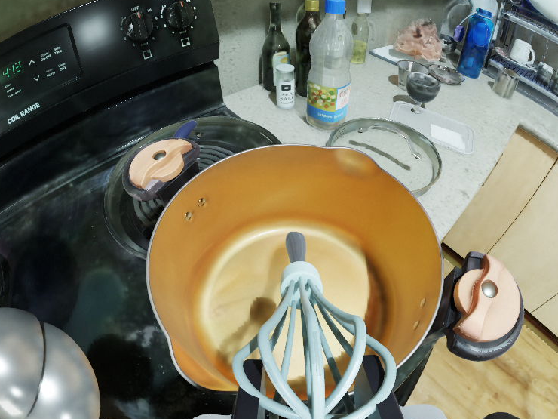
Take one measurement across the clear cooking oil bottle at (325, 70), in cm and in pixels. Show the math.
Physical size: about 8.1 cm
Edges: (309, 70), (349, 72)
Size in the image = sqrt((349 - 309)^2 + (72 - 70)^2) = 40 px
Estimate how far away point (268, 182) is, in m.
0.312
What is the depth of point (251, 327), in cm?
27.0
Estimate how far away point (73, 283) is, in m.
0.299
